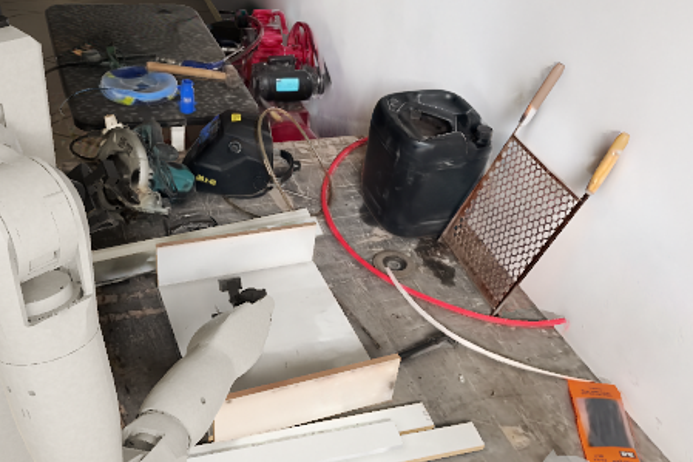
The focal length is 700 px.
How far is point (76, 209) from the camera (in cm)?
71.5
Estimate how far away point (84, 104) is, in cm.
224.0
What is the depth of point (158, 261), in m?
1.655
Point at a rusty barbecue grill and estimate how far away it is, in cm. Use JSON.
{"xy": [602, 167], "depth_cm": 159.3}
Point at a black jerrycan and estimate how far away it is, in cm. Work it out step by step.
Position in the image: (420, 180)
Opposite edges: (414, 237), (438, 89)
Size in the image = sqrt((438 - 414)^2 + (237 - 89)^2) = 150 px
Actual size: about 44.1 cm
Distance from the camera = focal length * actual size / size in the image = 700 * 44.1 / 150 = 205.8 cm
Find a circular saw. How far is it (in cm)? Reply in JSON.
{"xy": [142, 184], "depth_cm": 181.5}
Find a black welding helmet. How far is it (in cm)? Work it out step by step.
Position in the image: (232, 141)
Opposite edges: (216, 116), (233, 194)
Size in the image = sqrt((233 - 216)^2 + (194 - 116)^2) = 80 px
Actual size: about 22.8 cm
Distance from the camera = focal length * actual size / size in the image = 700 * 22.8 / 80 = 199.5 cm
